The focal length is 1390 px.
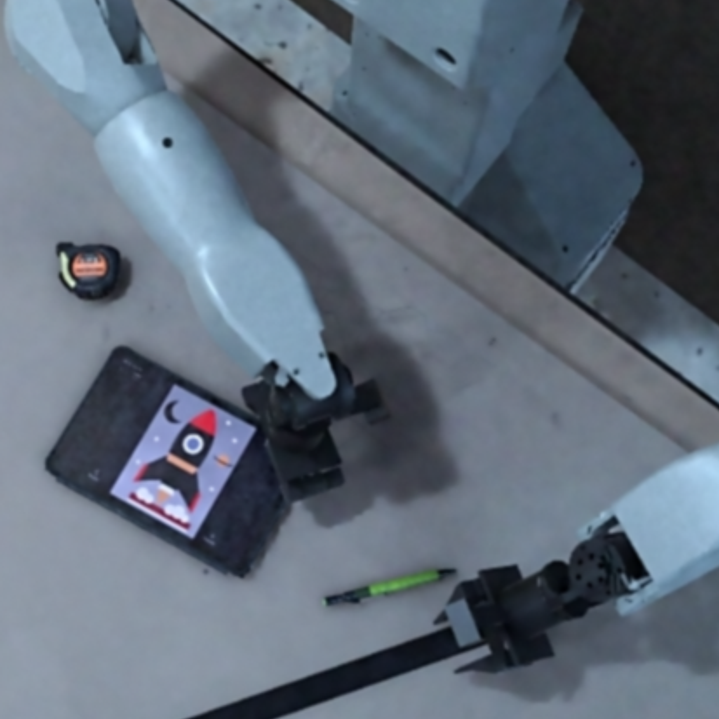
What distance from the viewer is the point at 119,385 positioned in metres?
1.553

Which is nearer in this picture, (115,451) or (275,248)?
(275,248)

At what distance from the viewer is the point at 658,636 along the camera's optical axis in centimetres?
151.4

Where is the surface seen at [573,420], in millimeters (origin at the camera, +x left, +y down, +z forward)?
(-242, 69, 1582)

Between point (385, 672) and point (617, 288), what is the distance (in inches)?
47.54

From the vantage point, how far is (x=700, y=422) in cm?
159.7

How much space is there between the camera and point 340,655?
1491 millimetres

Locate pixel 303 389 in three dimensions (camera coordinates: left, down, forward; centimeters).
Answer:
(5.3, 2.8, 130.8)

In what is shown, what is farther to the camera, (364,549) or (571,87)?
(571,87)

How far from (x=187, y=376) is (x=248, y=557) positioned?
222 mm

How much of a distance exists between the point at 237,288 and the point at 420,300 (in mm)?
363

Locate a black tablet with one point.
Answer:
(181,436)

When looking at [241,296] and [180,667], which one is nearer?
[241,296]

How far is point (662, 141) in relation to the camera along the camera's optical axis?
2.281 meters

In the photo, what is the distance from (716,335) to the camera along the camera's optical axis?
8.191 feet

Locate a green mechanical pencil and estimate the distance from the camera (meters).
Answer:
[359, 592], 1.501 meters

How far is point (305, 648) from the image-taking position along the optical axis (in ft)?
4.891

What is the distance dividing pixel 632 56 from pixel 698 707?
1099mm

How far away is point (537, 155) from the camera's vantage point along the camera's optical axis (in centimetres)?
210.3
